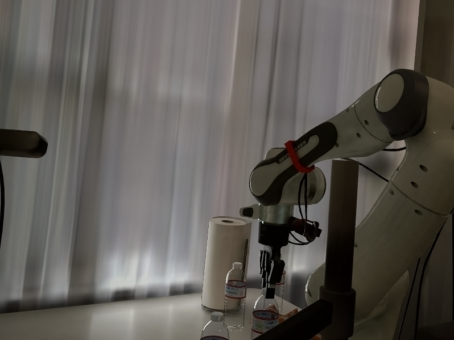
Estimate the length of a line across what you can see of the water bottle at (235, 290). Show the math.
Physical size ≈ 18.0 cm
Endpoints: (233, 331), (237, 268)
Apparent size = sqrt((237 - 233)^2 + (331 - 268)^2) = 63 px
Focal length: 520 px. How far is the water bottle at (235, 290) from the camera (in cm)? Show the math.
Distance from the camera = focal length * physical size / apparent size = 520 * 18.0 / 63 = 148.6 cm
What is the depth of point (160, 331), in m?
1.485
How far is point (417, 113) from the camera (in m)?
0.822
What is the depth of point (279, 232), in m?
1.226
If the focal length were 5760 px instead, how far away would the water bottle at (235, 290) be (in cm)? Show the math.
Distance from the camera = focal length * physical size / apparent size = 5760 * 18.0 / 63 = 1645.7 cm
